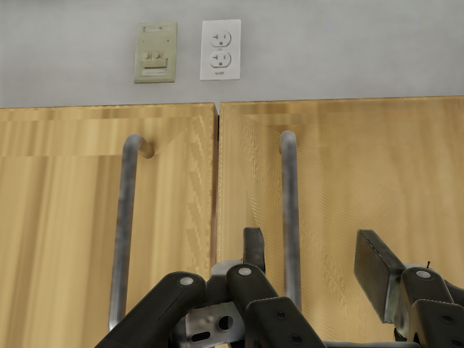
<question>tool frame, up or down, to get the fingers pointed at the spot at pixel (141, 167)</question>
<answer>Move up.</answer>
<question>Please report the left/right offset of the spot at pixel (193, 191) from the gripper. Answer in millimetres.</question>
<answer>From here, 56 millimetres left.</answer>
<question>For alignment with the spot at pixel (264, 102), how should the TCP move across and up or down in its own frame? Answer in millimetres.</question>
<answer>Move 13 millimetres left and 57 millimetres up.</answer>
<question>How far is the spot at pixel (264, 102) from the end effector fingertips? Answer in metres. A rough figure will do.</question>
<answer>My estimate: 0.10 metres.</answer>
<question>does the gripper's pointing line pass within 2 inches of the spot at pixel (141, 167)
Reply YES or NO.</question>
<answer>NO</answer>
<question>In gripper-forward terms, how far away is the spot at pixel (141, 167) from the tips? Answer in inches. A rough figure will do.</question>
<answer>3 inches more.</answer>
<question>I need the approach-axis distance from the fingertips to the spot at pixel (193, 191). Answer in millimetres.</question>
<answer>59 millimetres along the approach axis.</answer>
